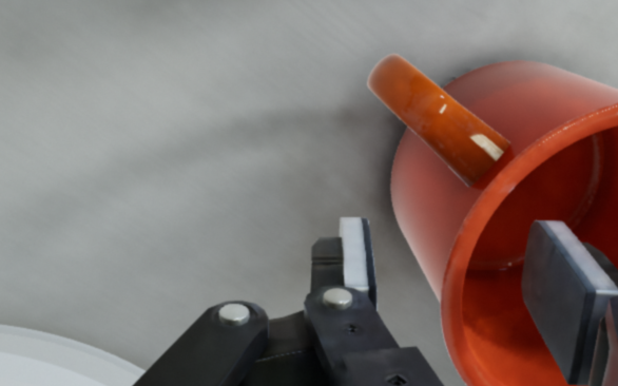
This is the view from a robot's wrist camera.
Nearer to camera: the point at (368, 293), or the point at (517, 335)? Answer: point at (368, 293)
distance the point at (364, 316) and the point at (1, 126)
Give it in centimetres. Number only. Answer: 14.7
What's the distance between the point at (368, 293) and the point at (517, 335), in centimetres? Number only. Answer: 10.2
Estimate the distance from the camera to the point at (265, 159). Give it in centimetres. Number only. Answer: 22.5
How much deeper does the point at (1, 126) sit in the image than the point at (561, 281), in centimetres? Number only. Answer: 6.9
